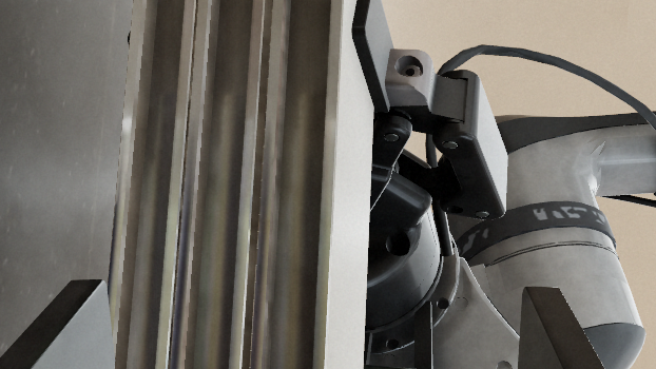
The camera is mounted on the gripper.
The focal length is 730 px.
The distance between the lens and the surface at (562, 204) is 16.5 inches.
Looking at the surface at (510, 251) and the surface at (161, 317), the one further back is the surface at (510, 251).
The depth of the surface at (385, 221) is 11.7 inches.
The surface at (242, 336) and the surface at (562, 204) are 11.0 inches apart.
